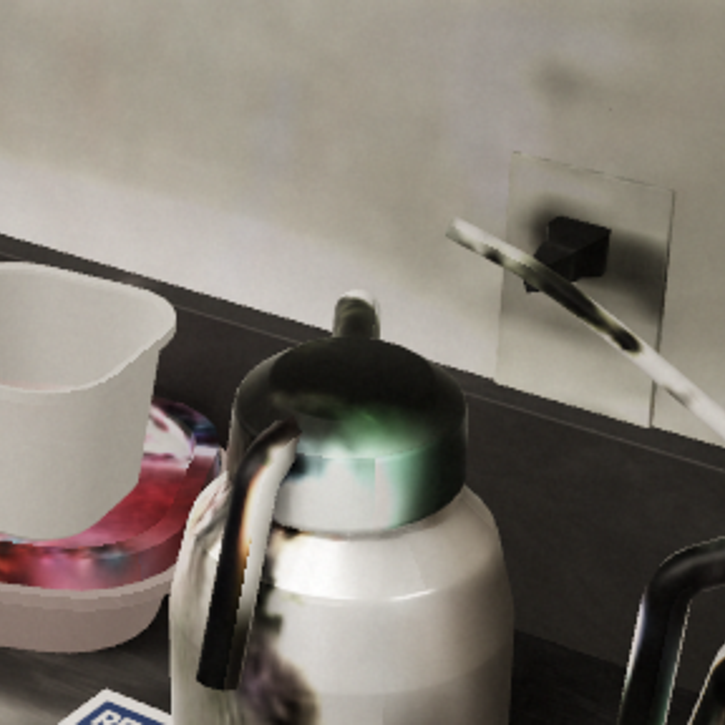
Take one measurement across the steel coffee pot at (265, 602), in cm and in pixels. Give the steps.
Actual size ~ 10.5 cm
Edges: (194, 507), (485, 507)
Size in the image = 485 - 194 = 291 px
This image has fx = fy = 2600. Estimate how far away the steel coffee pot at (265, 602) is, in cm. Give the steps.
Depth = focal length * actual size / size in the image = 2600 * 10.5 / 291 = 93.8 cm
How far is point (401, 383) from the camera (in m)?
0.910
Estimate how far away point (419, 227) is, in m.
1.059
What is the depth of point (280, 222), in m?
1.100
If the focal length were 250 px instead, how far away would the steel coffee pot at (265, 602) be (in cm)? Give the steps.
Depth = focal length * actual size / size in the image = 250 * 10.5 / 291 = 9.0 cm
